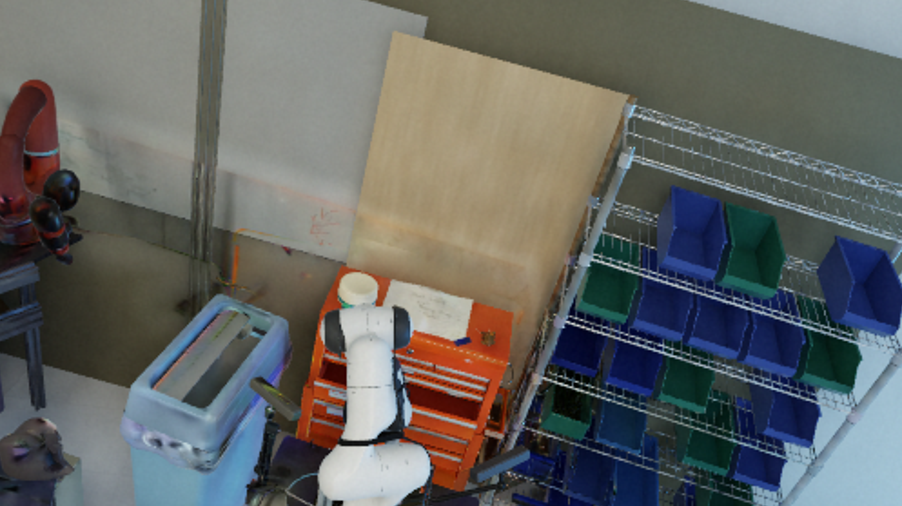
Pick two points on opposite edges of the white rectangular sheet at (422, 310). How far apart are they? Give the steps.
Physical size ≈ 27.9 cm
Edges: (384, 300), (468, 323)
Size in pixels = √((468 - 384)² + (323 - 300)²) = 87 px
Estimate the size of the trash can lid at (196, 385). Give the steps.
Physical size ≈ 49.6 cm
Edges: (162, 433), (254, 306)
Size in pixels = √((254 - 162)² + (433 - 306)²) = 157 px
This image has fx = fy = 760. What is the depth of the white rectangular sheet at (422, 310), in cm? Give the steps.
Depth = focal length · physical size / size in pixels = 760 · 27.9 / 87 = 243.7 cm
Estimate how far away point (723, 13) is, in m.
2.039
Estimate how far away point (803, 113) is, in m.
2.148
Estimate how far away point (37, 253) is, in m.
2.651
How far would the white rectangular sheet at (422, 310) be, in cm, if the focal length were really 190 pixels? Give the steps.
Depth = focal length · physical size / size in pixels = 190 · 27.9 / 87 = 60.9 cm
